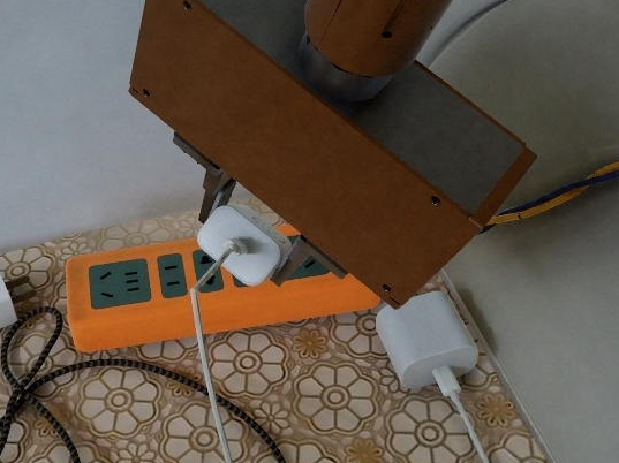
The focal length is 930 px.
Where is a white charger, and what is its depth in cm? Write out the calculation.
Position in the image: (249, 252)
Opposite edges: (209, 215), (275, 268)
Size in the image = sqrt((275 - 209)^2 + (268 - 215)^2) = 85 px
True size: about 4.3 cm
Distance from the camera = focal length * true size / size in the image = 930 * 4.3 / 85 = 47.0 cm
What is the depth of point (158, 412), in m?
0.522
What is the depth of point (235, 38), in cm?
34.3
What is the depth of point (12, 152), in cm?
58.2
